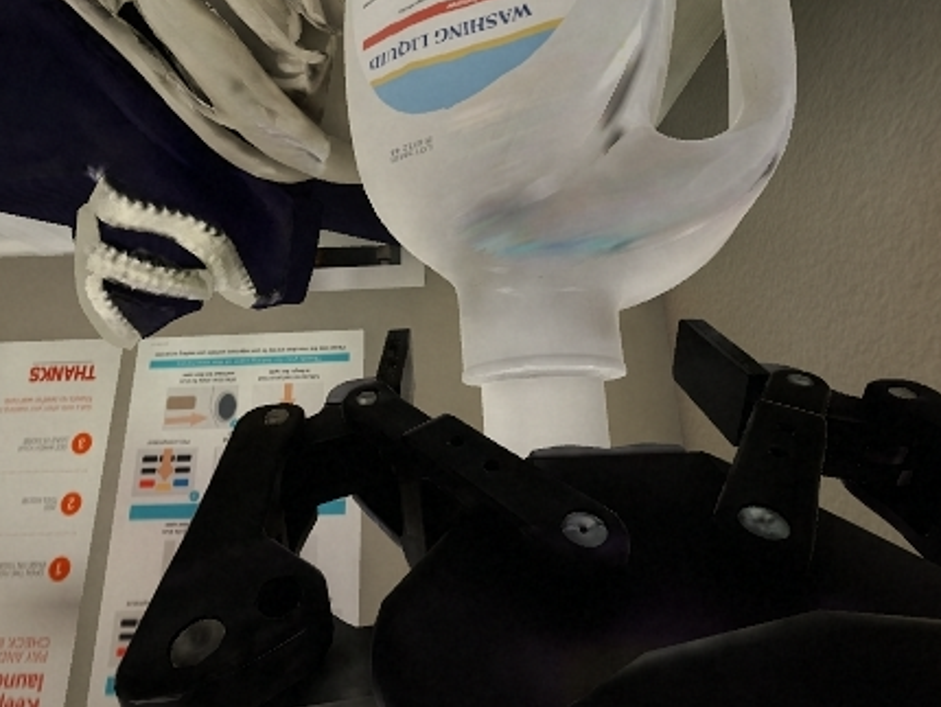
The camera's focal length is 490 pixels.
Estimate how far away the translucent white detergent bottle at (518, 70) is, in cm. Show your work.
Actual size ≈ 16.8 cm
Opposite edges: (346, 79), (796, 58)
Apparent size = √((796 - 346)² + (79 - 58)²) = 450 px
Depth = focal length · actual size / apparent size = 490 · 16.8 / 450 = 18.3 cm
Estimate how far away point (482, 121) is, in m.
0.171
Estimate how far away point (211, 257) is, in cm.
36.0
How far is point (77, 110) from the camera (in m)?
0.301
